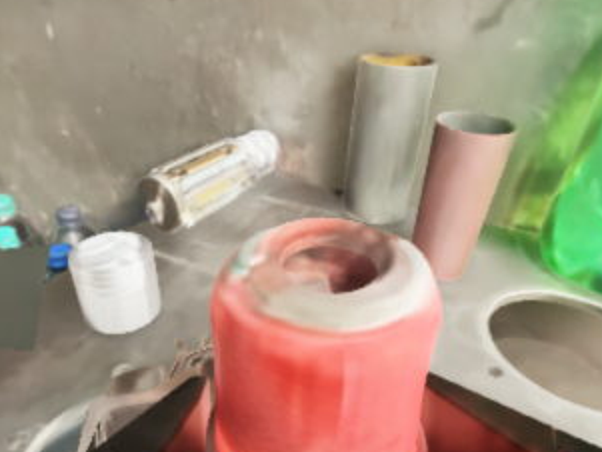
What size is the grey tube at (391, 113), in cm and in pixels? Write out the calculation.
Real span ≈ 12.8 cm
Edges: (378, 223), (399, 52)
Span in pixels = sqrt((399 - 378)^2 + (223 - 52)^2) = 172 px
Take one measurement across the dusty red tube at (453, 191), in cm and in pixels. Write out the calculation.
Real span ≈ 4.0 cm
Edges: (424, 181), (488, 205)
Span in pixels = sqrt((488 - 424)^2 + (205 - 181)^2) = 68 px
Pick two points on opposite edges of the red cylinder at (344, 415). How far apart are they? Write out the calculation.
Real span ≈ 3.7 cm
Edges: (210, 412), (419, 418)
Span in pixels = sqrt((419 - 210)^2 + (418 - 412)^2) = 209 px
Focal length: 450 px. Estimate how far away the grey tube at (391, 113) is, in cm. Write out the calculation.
Depth = focal length * real span / span in pixels = 450 * 12.8 / 172 = 33.5 cm
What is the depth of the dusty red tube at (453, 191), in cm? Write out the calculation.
Depth = focal length * real span / span in pixels = 450 * 4.0 / 68 = 26.5 cm
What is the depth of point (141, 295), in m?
0.25
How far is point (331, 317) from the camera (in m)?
0.06
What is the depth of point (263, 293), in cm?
6.6
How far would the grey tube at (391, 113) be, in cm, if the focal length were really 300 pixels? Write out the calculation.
Depth = focal length * real span / span in pixels = 300 * 12.8 / 172 = 22.3 cm
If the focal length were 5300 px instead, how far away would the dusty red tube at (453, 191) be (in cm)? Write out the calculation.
Depth = focal length * real span / span in pixels = 5300 * 4.0 / 68 = 311.8 cm
